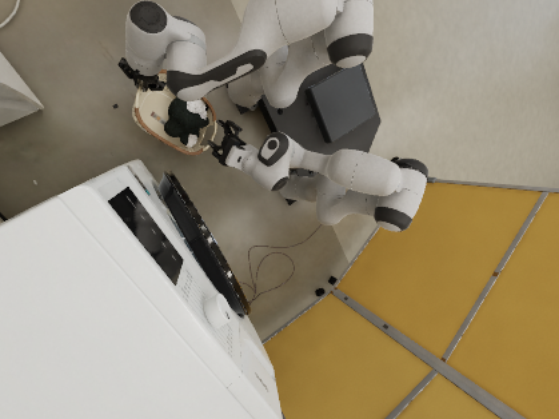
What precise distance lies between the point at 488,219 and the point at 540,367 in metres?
0.589

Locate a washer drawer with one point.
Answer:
[255,402]

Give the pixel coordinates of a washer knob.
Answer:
(216, 302)

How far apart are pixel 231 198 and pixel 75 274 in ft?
3.014

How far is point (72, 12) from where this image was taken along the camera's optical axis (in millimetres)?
884

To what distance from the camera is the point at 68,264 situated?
330mm

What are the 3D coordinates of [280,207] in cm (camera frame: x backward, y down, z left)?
(-136.8, -1.1, -0.7)

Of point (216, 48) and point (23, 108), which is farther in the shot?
point (216, 48)

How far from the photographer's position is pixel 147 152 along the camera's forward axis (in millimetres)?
1057

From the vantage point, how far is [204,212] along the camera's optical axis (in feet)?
3.938

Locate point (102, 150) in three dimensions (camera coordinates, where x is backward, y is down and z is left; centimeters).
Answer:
(-98.9, -22.3, 66.5)

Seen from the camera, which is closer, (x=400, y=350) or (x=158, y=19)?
(x=158, y=19)

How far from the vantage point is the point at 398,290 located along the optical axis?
1.252 meters

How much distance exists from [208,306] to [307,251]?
1079mm

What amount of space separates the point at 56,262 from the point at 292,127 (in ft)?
3.302

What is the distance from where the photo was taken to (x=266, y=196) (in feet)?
4.334

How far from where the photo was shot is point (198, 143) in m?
1.066

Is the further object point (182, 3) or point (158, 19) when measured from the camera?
point (182, 3)

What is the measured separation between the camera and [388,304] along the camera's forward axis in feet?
4.056
